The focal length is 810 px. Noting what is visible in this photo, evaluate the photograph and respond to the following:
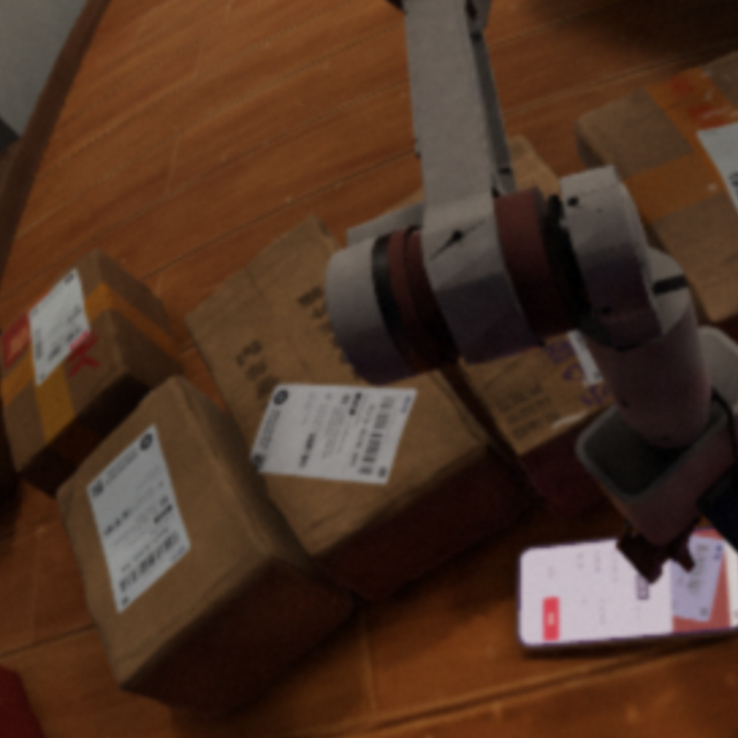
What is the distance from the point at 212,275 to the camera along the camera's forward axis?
0.948 meters

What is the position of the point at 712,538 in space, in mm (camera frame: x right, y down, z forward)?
(232, 112, 501)

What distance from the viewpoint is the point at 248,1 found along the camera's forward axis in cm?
139.1

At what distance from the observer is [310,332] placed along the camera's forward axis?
25.69 inches

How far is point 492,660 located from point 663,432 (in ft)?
1.003

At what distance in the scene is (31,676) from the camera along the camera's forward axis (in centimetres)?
77.1

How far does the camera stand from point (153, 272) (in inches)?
40.17

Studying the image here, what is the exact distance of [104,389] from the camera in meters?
0.726

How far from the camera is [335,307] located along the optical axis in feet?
0.788

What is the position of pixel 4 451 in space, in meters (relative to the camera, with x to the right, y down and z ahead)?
(-0.447, 0.082, 0.917)

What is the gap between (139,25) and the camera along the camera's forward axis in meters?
1.615
